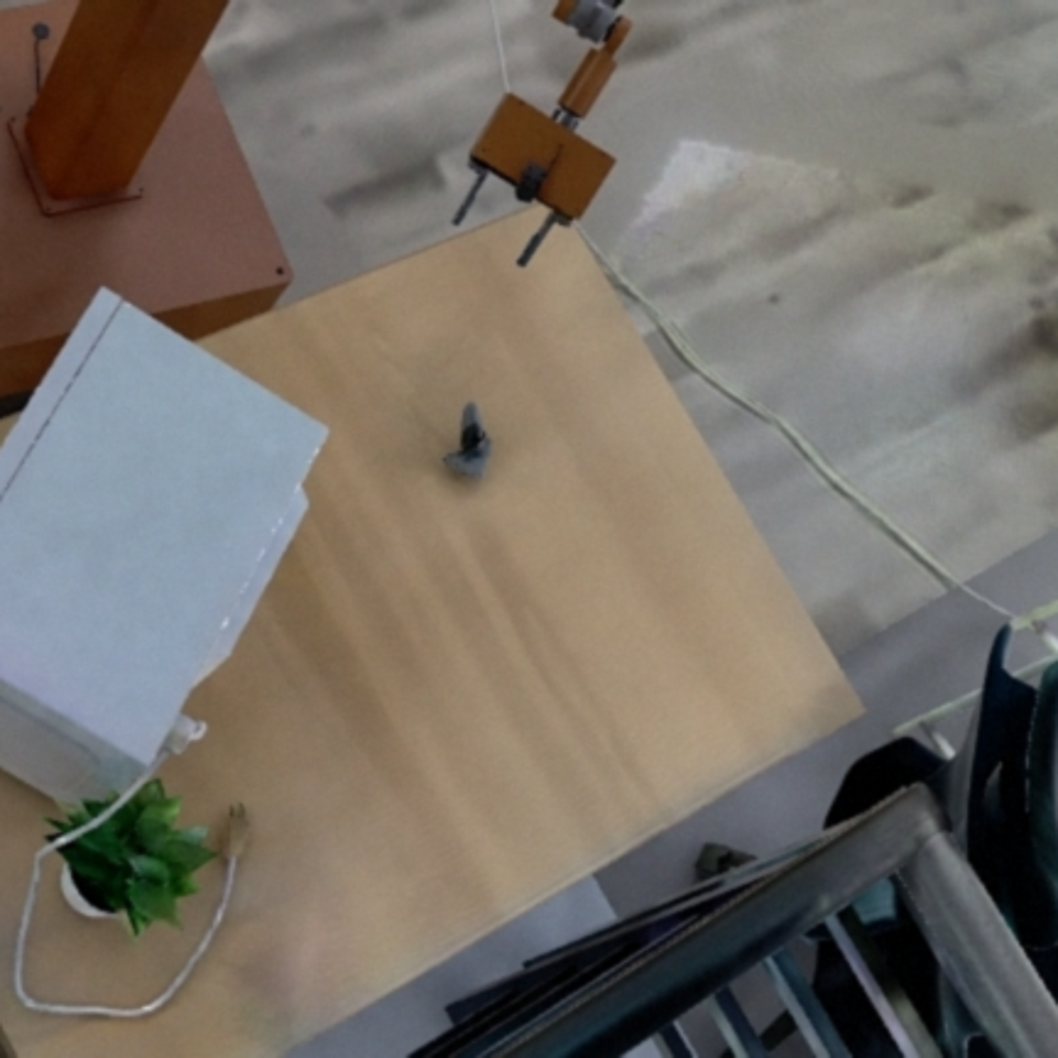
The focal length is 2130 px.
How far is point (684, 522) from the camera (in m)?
2.857
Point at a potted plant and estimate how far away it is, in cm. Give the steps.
Location: (121, 851)
Edges: (85, 913), (203, 827)
Size in the image = sqrt((203 - 85)^2 + (913 - 827)^2) = 146 px
Physical size: about 15.8 cm
Depth = focal length * physical size / size in the image = 2130 * 15.8 / 146 = 230.5 cm
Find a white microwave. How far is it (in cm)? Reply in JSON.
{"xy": [113, 527], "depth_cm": 228.3}
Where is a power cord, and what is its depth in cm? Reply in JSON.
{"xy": [231, 841], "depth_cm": 246.2}
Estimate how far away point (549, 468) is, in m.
2.816
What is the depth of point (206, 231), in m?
3.370
